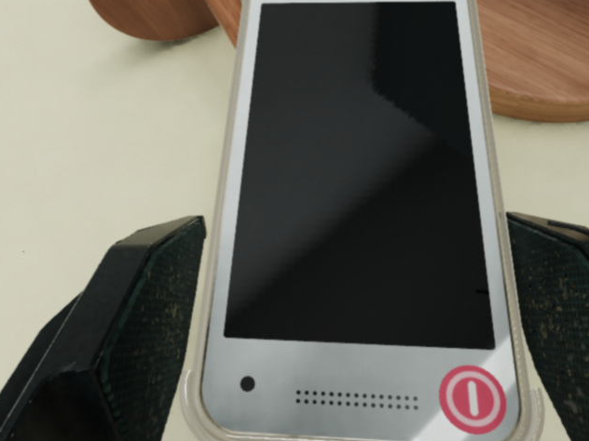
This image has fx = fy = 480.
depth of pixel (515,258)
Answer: roughly 9.6 cm
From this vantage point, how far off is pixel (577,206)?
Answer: roughly 18.6 cm
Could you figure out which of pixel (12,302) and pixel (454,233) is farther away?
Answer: pixel (12,302)
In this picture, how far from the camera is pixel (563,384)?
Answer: roughly 7.9 cm
